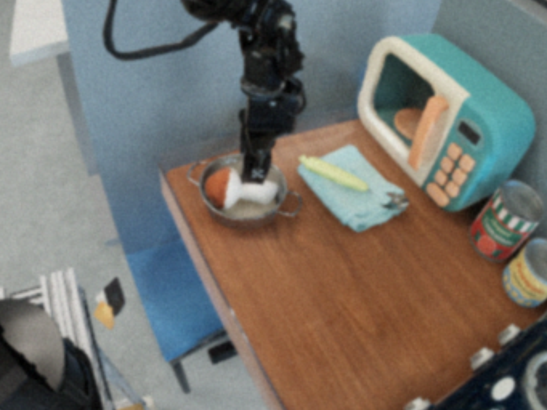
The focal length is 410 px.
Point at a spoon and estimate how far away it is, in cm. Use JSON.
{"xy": [326, 168], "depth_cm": 50.8}
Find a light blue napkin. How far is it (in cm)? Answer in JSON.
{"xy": [353, 207], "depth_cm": 48.5}
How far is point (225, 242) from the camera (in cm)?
44.4
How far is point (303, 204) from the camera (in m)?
0.495
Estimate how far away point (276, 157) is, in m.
0.542
